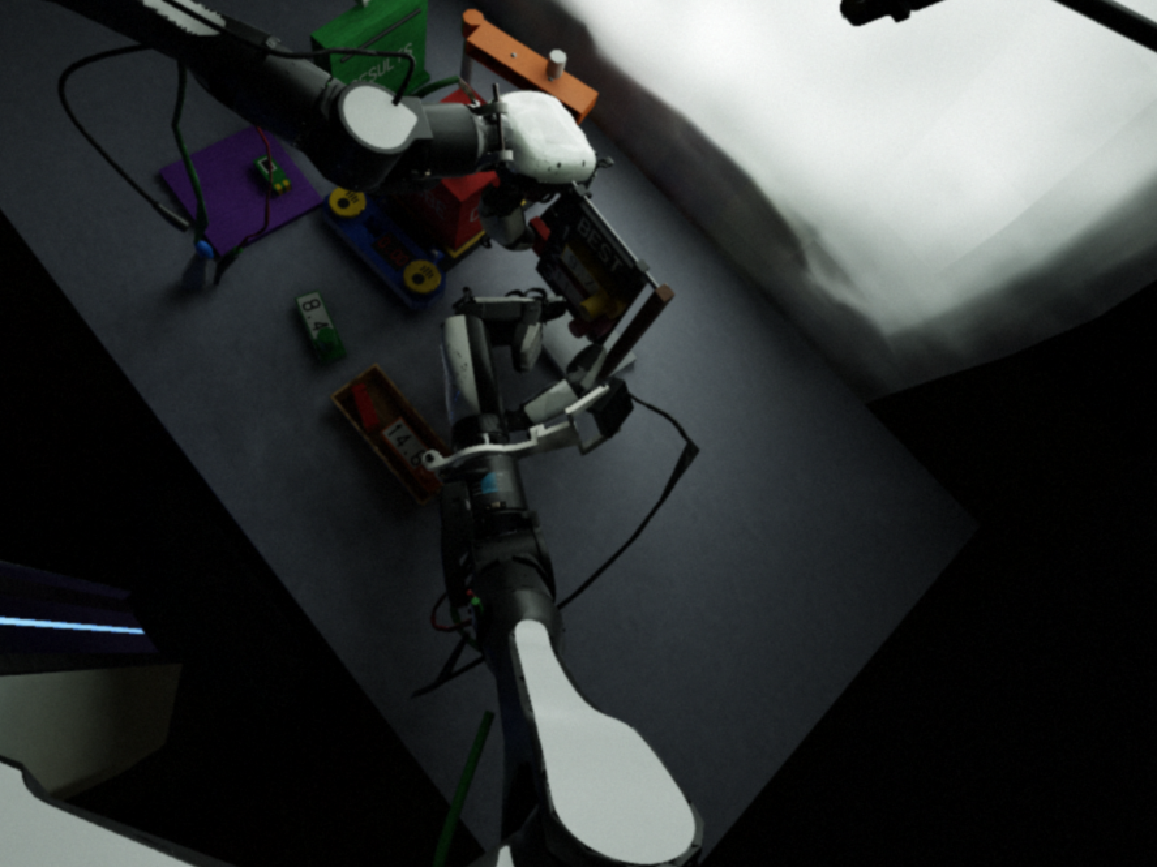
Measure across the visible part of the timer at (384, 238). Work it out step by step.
Actual span ≈ 16.3 cm
Edge pixels: (335, 189), (443, 297)
Apparent span = sqrt((443 - 335)^2 + (297 - 189)^2) = 153 px
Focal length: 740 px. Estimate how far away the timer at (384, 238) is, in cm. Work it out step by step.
Depth = focal length * actual span / apparent span = 740 * 16.3 / 153 = 78.8 cm
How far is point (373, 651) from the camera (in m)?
0.666
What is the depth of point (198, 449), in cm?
70.1
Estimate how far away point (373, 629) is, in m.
0.672
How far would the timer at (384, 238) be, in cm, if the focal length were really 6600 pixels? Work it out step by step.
Depth = focal length * actual span / apparent span = 6600 * 16.3 / 153 = 703.1 cm
